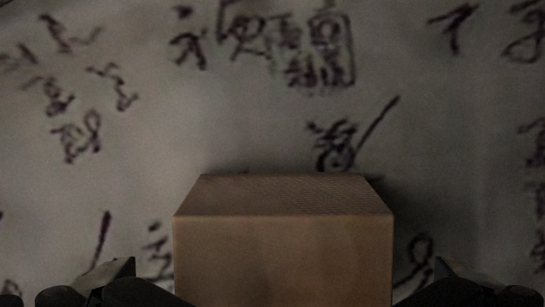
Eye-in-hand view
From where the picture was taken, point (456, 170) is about 0.20 m away.
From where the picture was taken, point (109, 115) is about 0.20 m away.
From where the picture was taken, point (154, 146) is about 0.20 m away.
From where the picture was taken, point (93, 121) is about 0.20 m away.
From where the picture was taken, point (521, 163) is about 0.20 m away.
